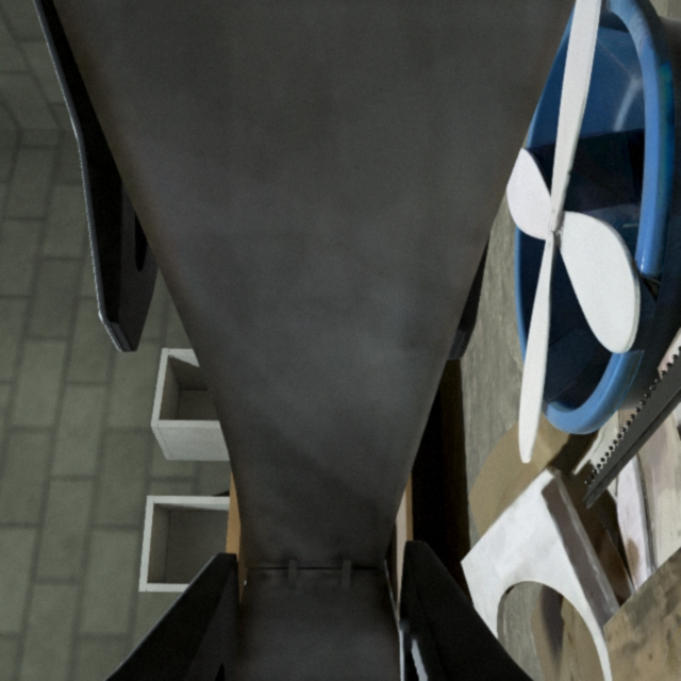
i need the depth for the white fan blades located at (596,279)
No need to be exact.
About 49 cm from the camera.
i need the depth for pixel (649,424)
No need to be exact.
About 27 cm from the camera.
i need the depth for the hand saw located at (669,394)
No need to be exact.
About 26 cm from the camera.
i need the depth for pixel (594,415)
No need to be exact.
About 50 cm from the camera.
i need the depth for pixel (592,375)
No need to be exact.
About 65 cm from the camera.
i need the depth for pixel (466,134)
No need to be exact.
About 8 cm from the camera.
